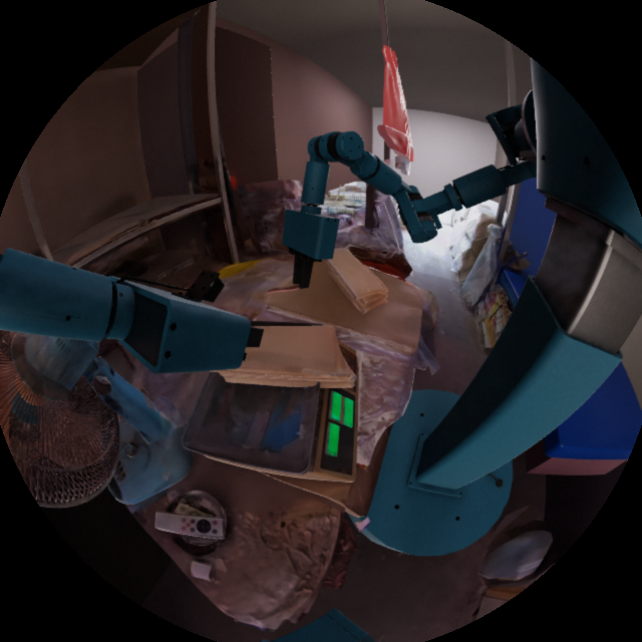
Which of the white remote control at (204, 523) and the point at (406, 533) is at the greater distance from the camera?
The point at (406, 533)
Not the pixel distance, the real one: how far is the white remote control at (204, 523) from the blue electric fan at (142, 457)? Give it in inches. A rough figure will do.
About 8 inches
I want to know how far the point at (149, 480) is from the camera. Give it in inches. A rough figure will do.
About 12 inches
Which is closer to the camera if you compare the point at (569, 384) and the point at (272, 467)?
The point at (569, 384)
